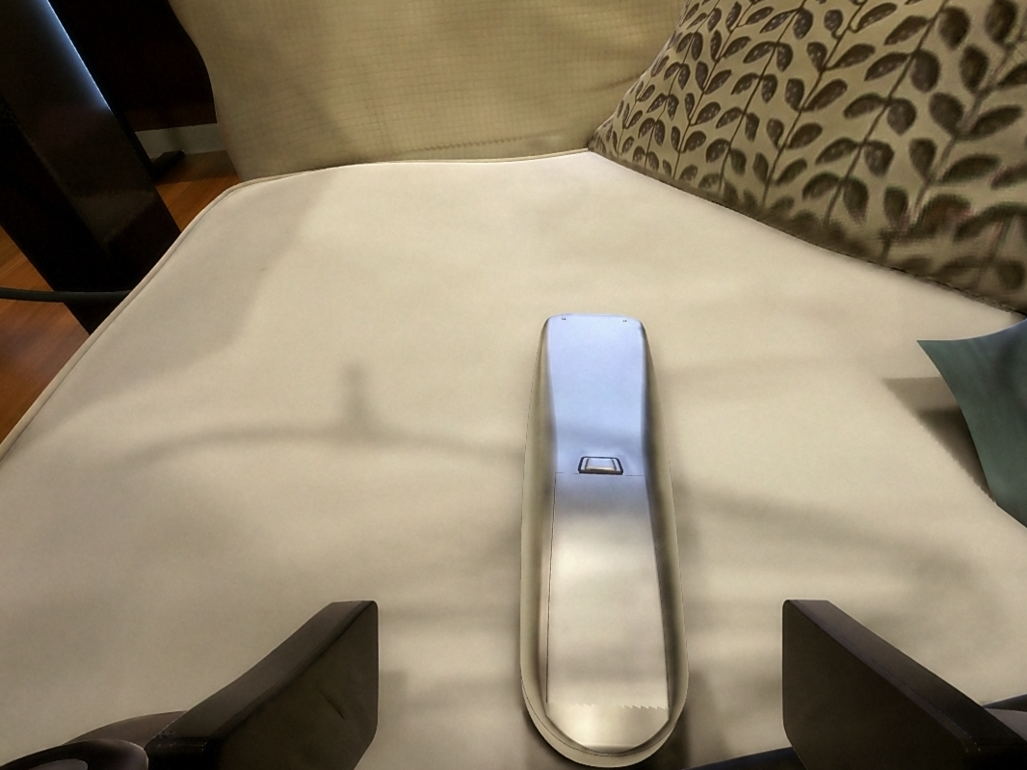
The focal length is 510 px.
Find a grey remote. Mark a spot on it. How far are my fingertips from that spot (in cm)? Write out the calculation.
Where the fingertips would meet: pixel (577, 647), depth ≈ 8.6 cm
Grey remote: pixel (618, 671), depth ≈ 10.1 cm
Ahead = object depth − fingertip depth = 10.1 − 8.6 = 1.5 cm
Right of the fingertips ≈ 0.8 cm
Down from the fingertips ≈ 1.2 cm
Straight-line distance = √(ahead² + right² + down²) = √(1.5² + 0.8² + 1.2²) = 2.1 cm
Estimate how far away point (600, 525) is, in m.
0.125
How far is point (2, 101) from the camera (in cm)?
28.9
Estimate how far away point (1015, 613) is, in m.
0.136
